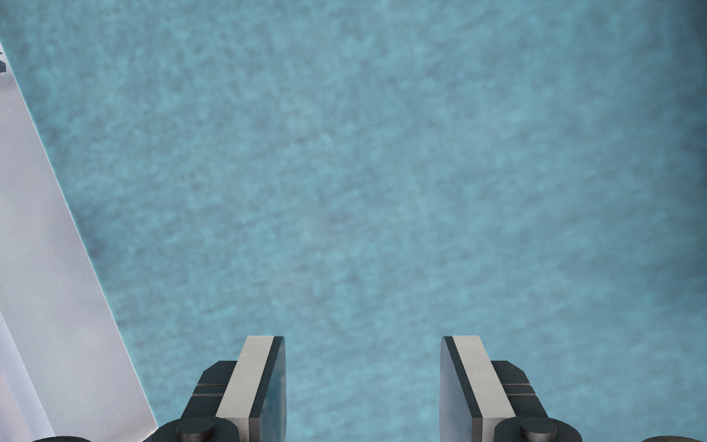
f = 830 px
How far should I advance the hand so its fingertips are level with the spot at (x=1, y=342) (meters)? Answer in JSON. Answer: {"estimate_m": 0.315}
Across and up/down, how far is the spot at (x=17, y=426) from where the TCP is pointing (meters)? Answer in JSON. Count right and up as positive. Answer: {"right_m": -0.200, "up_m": -0.162}
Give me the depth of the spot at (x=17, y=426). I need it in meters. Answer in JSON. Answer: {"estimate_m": 0.488}
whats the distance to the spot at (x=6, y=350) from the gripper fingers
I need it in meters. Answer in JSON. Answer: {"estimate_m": 0.396}
